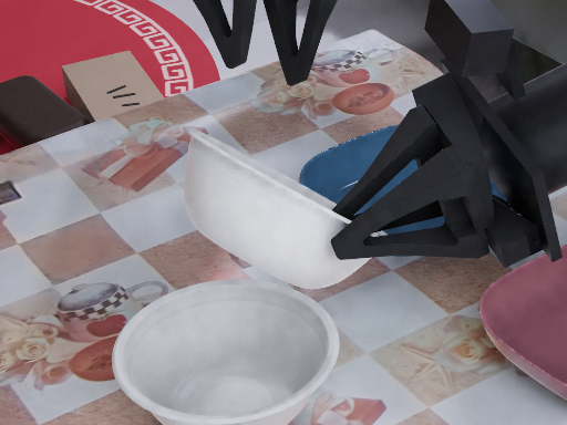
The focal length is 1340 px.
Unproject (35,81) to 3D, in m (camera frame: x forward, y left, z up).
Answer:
(1.574, 0.290, 0.154)

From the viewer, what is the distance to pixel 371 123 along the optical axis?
1.103m

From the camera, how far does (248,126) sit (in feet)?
3.608

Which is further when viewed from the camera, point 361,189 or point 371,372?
point 371,372

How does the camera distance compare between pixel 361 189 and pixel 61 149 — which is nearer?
pixel 361 189

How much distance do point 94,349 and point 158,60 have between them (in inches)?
33.41

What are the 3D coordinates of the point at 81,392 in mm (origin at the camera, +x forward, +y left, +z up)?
(844, 127, -113)

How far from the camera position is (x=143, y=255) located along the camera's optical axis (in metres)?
0.969

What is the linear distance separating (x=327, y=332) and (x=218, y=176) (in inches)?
6.15

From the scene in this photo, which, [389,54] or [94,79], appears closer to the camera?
[389,54]

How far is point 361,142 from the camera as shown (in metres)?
1.033

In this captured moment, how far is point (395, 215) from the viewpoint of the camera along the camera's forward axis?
0.672 m

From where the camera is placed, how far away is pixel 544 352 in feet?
2.763

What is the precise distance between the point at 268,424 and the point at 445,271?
0.705ft

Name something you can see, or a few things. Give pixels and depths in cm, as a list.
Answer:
- white bowl [224, 205]: 69.2 cm

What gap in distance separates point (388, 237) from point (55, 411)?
10.39 inches

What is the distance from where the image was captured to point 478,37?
60.7 cm

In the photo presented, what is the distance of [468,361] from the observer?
84.7 centimetres
